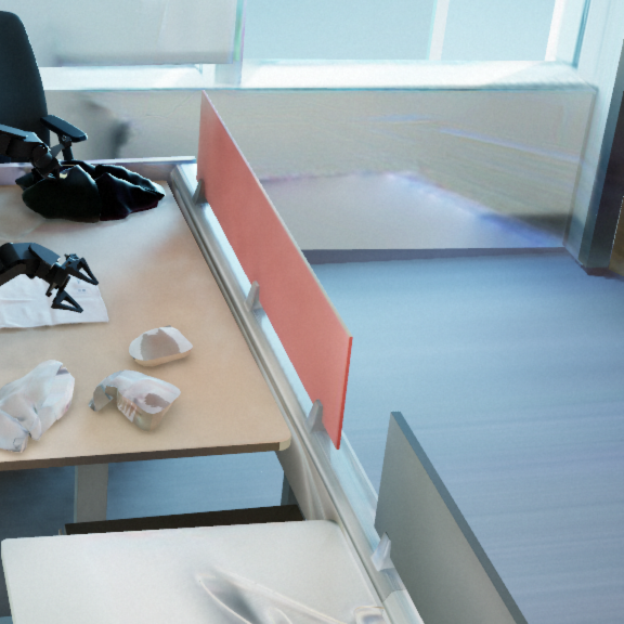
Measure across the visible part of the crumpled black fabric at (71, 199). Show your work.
Actual span ~ 19.8 cm
Opposite edges: (39, 214), (97, 188)
Span in the image = sqrt((97 - 39)**2 + (214 - 188)**2) = 64 px
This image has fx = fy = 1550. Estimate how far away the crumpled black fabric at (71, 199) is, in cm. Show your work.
Distance from the camera = focal length * actual span / span in the image = 1550 * 19.8 / 64 = 479.5 cm
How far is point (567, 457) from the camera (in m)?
5.161
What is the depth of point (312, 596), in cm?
329.4
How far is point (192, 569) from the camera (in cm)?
334.6
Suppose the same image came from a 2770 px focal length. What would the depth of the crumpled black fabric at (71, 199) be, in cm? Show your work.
Distance from the camera = focal length * actual span / span in the image = 2770 * 19.8 / 64 = 857.0 cm
